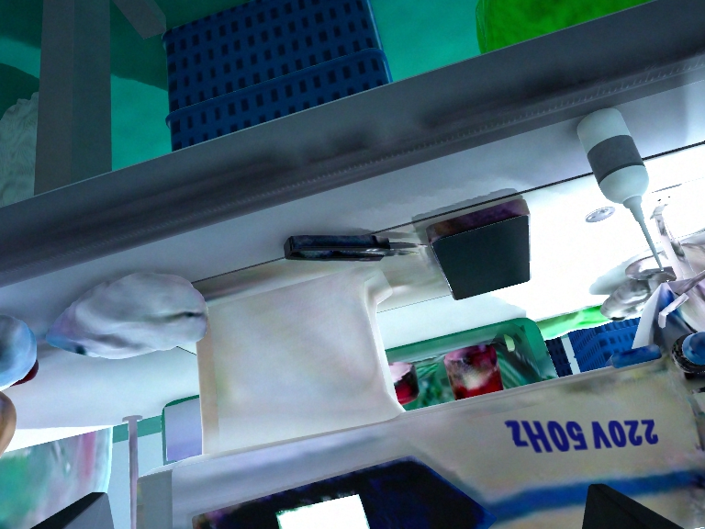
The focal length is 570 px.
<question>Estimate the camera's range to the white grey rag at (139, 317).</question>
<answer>Approx. 16.0 inches.</answer>
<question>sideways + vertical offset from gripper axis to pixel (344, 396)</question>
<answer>Left: 0.1 inches / down: 6.1 inches.</answer>
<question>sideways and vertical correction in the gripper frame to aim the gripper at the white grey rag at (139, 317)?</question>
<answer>Left: 5.8 inches / down: 3.5 inches.</answer>
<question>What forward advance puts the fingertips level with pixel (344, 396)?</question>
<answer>Approx. 11.4 inches.</answer>
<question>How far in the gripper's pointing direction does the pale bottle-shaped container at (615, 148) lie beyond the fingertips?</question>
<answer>Approx. 8.8 inches.</answer>
